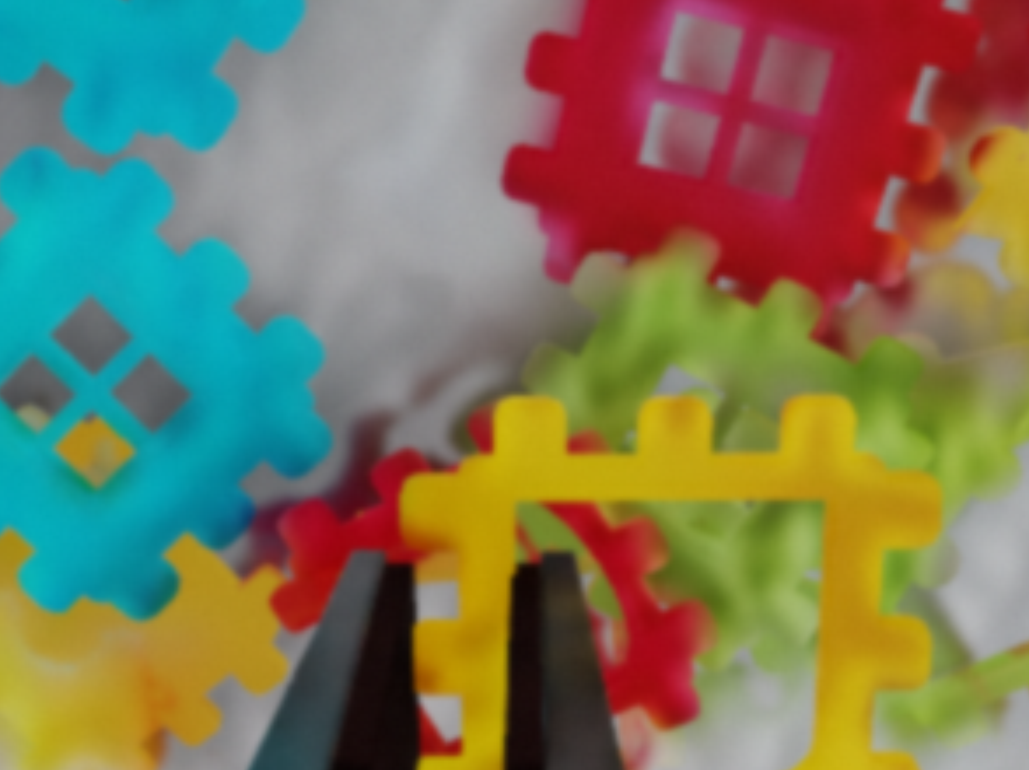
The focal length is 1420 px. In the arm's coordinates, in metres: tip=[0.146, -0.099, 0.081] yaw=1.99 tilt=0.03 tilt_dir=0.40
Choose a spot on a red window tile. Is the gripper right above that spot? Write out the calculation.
Red window tile: at (603, 138)
Spot straight below the gripper: (480, 499)
Error right in the picture ≈ 0.017 m
Error up in the picture ≈ 0.047 m
Picture right, in the arm's axes = (cos(yaw), sin(yaw)) = (cos(1.99), sin(1.99)) = (-0.407, 0.913)
Picture up, in the arm's axes = (-sin(yaw), cos(yaw)) = (-0.913, -0.407)
Move = error right × picture right + error up × picture up = 0.017 × (-0.407, 0.913) + 0.047 × (-0.913, -0.407) = (-0.050, -0.004) m
New position = tip + move = (0.146, -0.099) + (-0.050, -0.004) = (0.096, -0.103) m
Distance to move = √((-0.050)² + (-0.004)²) = 0.050 m
Lined up (within 0.02 m)? 0.050 ≥ 0.02, so no
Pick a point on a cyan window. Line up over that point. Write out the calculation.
Cyan window: at (180, 36)
Spot straight below the gripper: (480, 499)
Error right in the picture ≈ -0.037 m
Error up in the picture ≈ 0.059 m
Picture right, in the arm's axes = (cos(yaw), sin(yaw)) = (cos(1.99), sin(1.99)) = (-0.407, 0.913)
Picture up, in the arm's axes = (-sin(yaw), cos(yaw)) = (-0.913, -0.407)
Move = error right × picture right + error up × picture up = -0.037 × (-0.407, 0.913) + 0.059 × (-0.913, -0.407) = (-0.039, -0.058) m
New position = tip + move = (0.146, -0.099) + (-0.039, -0.058) = (0.107, -0.157) m
Distance to move = √((-0.039)² + (-0.058)²) = 0.070 m
Lined up before the move (within 0.02 m)? 0.070 ≥ 0.02, so no
